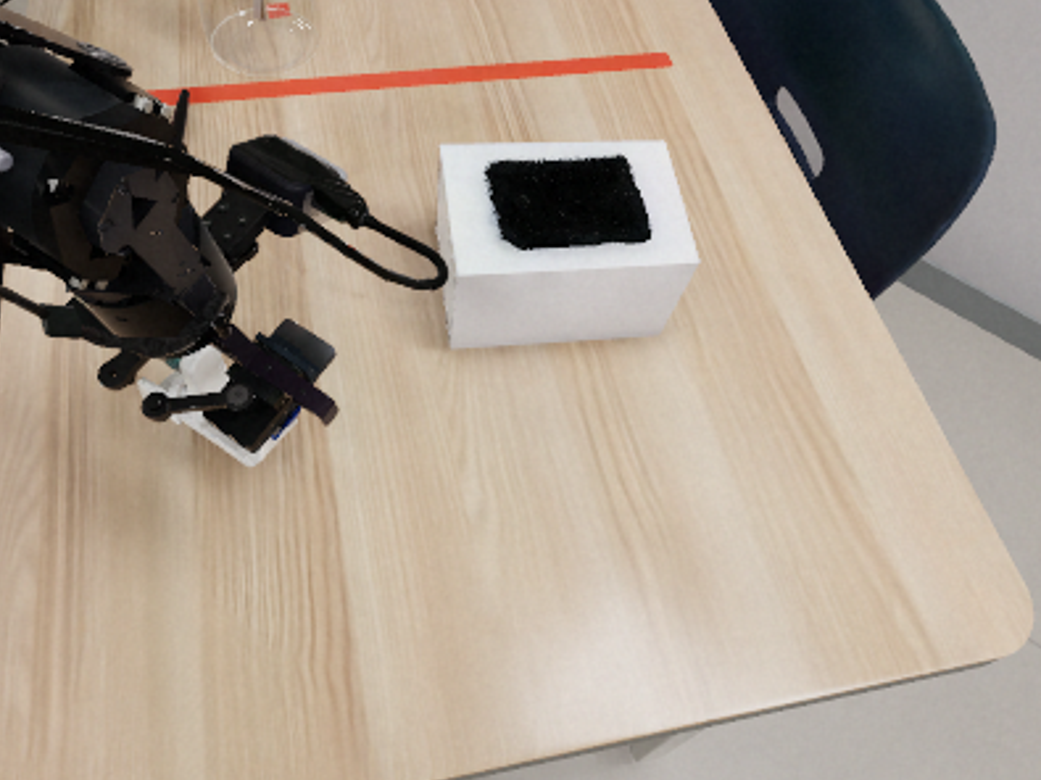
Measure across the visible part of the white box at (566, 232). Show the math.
True span ≈ 13.4 cm
Edge pixels: (561, 142), (574, 342)
Span in pixels = sqrt((574 - 561)^2 + (342 - 142)^2) = 200 px
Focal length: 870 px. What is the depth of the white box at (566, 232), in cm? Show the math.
Depth = focal length * true span / span in pixels = 870 * 13.4 / 200 = 58.3 cm
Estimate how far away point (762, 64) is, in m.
0.845
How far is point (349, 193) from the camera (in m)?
0.392
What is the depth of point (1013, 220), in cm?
139.8
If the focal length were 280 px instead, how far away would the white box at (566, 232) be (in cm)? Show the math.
Depth = focal length * true span / span in pixels = 280 * 13.4 / 200 = 18.8 cm
